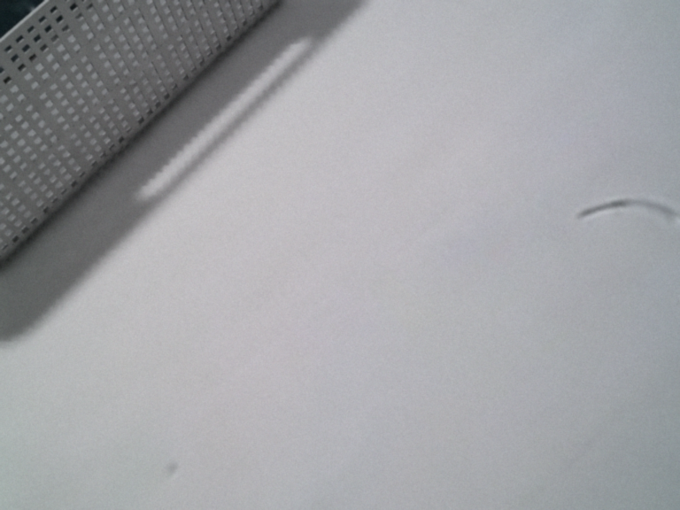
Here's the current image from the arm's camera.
| pixel column 12, row 114 z-depth (cm) | 32.3 |
| camera range to pixel column 1, row 49 (cm) | 30.3 |
| lens-to-pixel column 5, row 119 distance (cm) | 32.1 |
